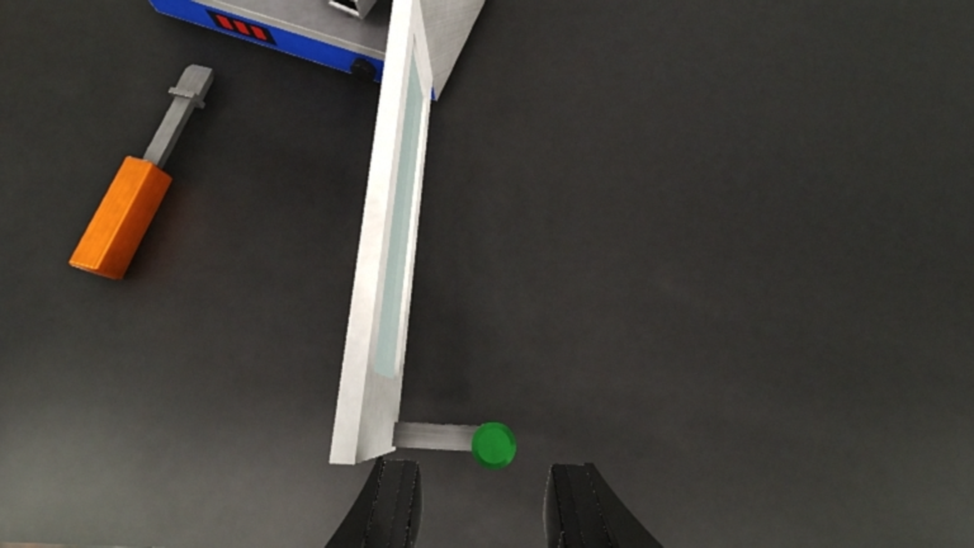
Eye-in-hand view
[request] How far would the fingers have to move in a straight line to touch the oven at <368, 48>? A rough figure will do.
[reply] approx. 24 cm
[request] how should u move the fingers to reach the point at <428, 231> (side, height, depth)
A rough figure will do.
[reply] left 3 cm / up 4 cm / forward 15 cm
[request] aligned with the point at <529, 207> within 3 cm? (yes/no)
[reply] no
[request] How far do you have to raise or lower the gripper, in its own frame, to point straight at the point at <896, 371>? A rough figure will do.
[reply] down 2 cm
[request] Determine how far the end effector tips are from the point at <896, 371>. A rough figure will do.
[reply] approx. 24 cm
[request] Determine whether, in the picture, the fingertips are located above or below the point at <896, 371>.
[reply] below
